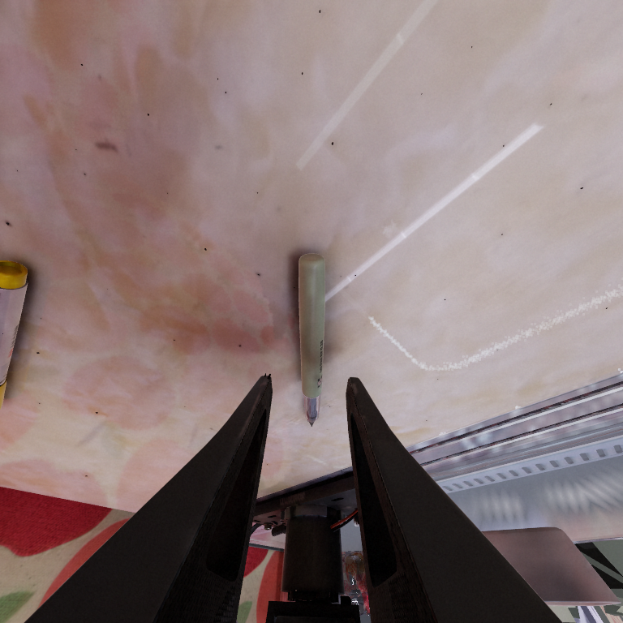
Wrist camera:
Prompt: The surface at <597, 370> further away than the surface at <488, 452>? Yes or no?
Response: No

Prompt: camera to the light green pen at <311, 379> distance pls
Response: 11.0 cm

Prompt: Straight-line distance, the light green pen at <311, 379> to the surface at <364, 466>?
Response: 4.2 cm

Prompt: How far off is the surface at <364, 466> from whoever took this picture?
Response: 8.2 cm

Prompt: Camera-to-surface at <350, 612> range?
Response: 18.7 cm

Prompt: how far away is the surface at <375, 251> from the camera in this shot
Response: 8.3 cm

